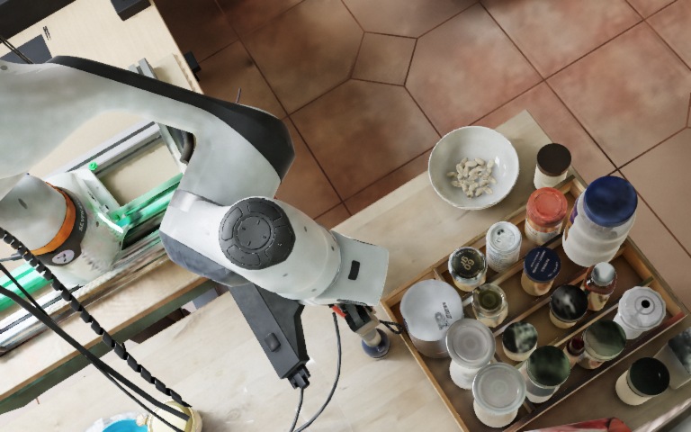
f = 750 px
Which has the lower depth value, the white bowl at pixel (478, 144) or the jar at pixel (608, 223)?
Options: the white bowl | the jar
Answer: the jar
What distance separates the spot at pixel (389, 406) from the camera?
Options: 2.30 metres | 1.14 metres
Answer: 1.14 metres
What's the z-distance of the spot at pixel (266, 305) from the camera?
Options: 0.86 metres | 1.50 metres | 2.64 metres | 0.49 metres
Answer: 0.86 metres
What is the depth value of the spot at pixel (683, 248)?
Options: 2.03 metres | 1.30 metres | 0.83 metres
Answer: 2.03 metres
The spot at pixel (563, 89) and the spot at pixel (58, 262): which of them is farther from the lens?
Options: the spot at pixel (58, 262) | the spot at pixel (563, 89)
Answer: the spot at pixel (563, 89)
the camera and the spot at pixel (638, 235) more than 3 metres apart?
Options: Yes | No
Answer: No
